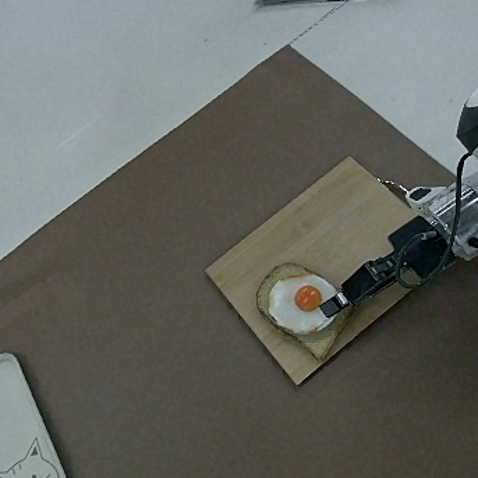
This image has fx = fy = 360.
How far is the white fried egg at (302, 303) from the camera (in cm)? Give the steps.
True span ≈ 8.6 cm
Opposite edges: (302, 274), (302, 334)
Span in pixels = 334 - 274 = 60 px
Distance = focal length · true span / span in pixels = 360 · 8.6 / 60 = 51.6 cm
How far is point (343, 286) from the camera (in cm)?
47.3
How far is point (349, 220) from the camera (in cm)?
60.1
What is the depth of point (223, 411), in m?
0.554
